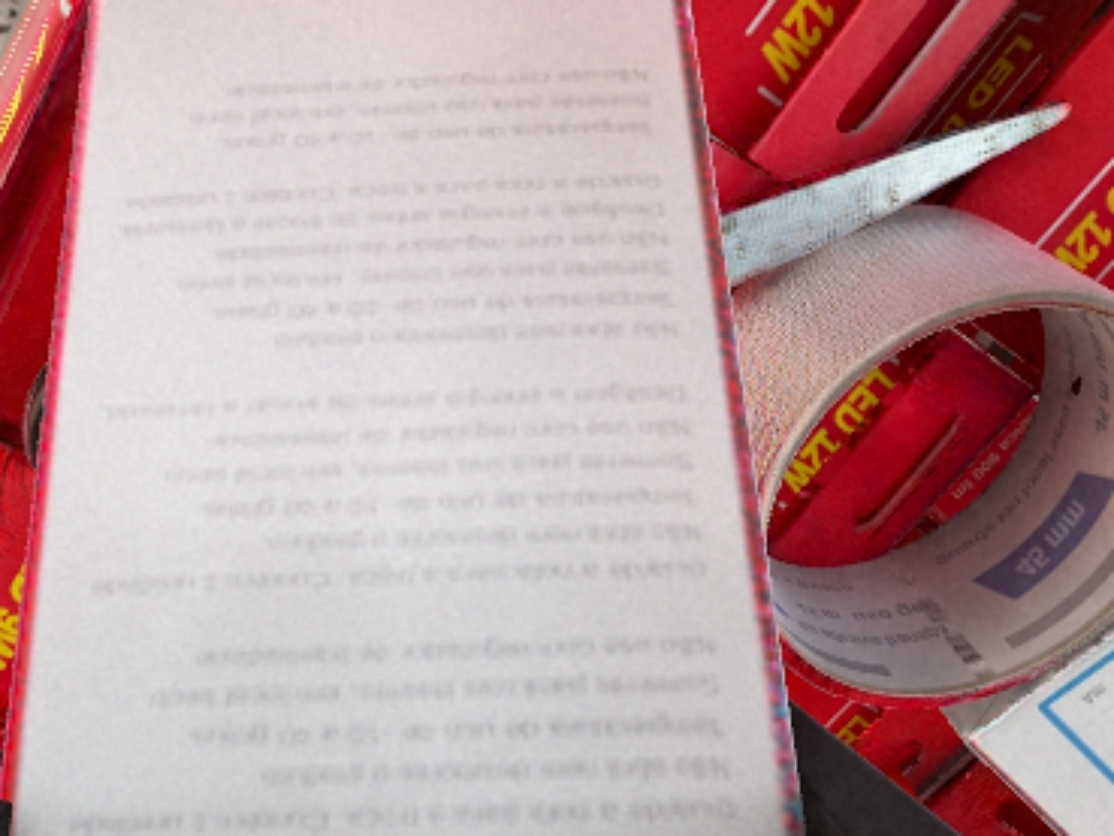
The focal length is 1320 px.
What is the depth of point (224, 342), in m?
0.109
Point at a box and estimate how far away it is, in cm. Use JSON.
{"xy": [342, 743], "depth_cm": 9.5}
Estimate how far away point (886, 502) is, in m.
0.282
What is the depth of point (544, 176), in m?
0.115
